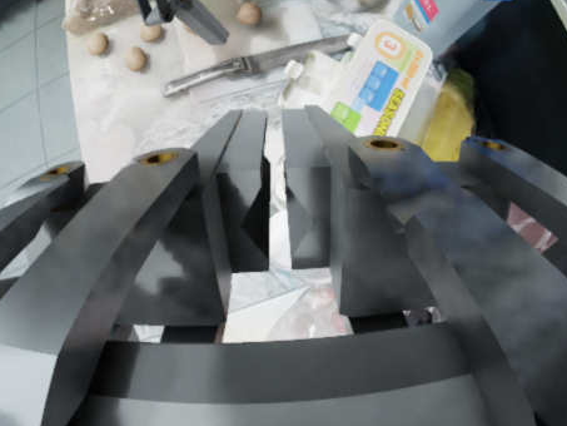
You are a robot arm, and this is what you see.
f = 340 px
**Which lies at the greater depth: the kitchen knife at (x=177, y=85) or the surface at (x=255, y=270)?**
The kitchen knife at (x=177, y=85)

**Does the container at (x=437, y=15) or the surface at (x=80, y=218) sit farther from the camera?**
The container at (x=437, y=15)

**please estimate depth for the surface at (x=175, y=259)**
About 4.8 centimetres

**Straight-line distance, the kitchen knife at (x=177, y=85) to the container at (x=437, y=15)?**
About 34.9 centimetres

